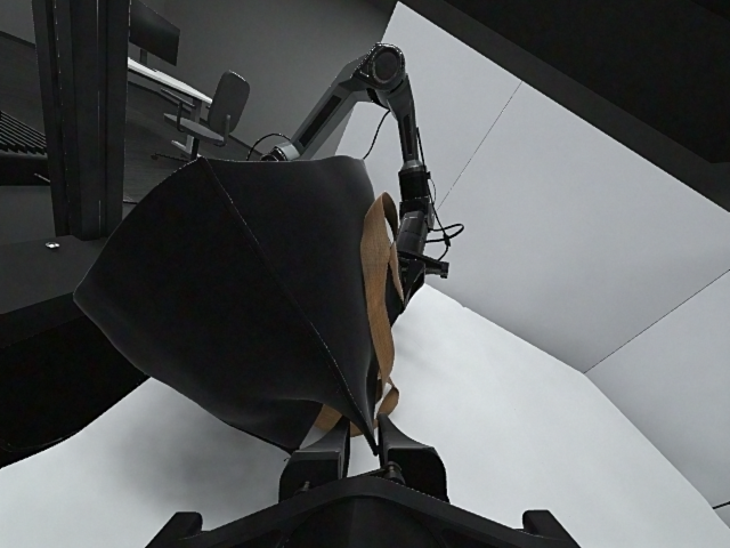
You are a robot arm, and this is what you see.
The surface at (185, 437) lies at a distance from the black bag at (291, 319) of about twenty centimetres.
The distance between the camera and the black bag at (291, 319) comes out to ten centimetres.
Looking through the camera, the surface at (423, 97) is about sixty-seven centimetres away.
